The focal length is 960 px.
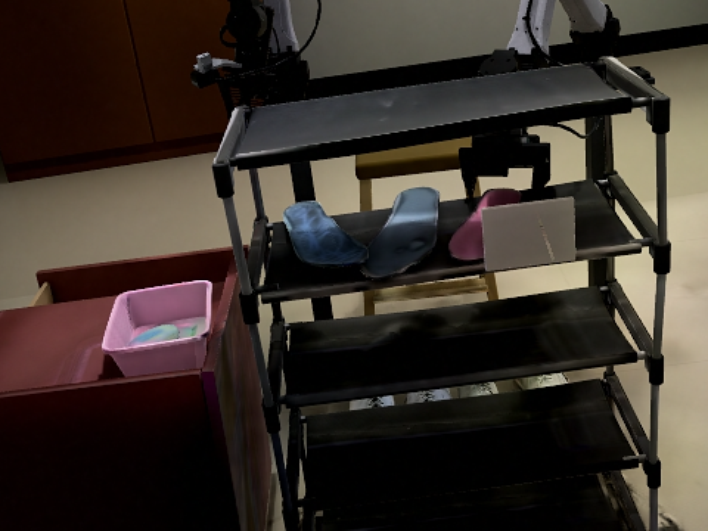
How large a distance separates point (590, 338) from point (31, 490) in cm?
83.6

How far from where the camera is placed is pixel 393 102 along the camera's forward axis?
1.35 meters

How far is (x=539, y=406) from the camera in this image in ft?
5.16

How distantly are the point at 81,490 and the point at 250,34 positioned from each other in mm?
746

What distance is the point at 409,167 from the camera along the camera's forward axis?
6.661 feet

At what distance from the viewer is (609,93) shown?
48.56 inches

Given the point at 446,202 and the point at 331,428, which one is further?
the point at 331,428

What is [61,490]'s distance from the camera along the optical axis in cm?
137.6

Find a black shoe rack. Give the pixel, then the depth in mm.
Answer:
[354, 466], 1485 mm

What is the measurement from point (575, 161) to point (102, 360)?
210.1cm

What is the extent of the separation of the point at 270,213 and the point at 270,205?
6.9cm

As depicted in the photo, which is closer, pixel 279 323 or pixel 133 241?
pixel 279 323

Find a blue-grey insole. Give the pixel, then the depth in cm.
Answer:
(407, 214), 142.5 cm

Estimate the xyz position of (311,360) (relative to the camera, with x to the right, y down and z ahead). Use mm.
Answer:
(-63, 143, 1439)

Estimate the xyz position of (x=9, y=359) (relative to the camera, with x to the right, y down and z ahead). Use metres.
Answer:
(-0.544, 0.148, 1.515)

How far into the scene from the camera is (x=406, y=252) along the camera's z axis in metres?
1.31

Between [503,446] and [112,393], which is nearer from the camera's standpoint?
[112,393]

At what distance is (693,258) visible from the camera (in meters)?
2.42

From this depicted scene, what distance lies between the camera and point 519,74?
1.37 m
